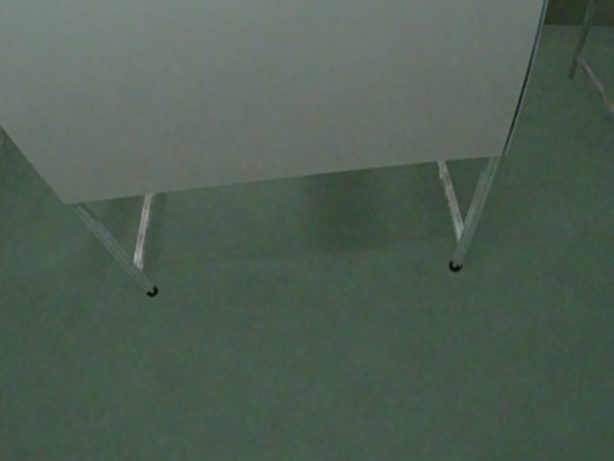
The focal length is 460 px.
The distance between the lens and point (183, 129) is 1.00 m.
Ranking point (70, 173) and point (96, 15) by depth, the farther comes out as point (70, 173).
Along the camera's viewing axis, point (140, 191) is 1.19 m out.
Between point (255, 32) and point (70, 173), the distance is 0.66 m.
The camera is separated from point (54, 182) by 1.13 m.
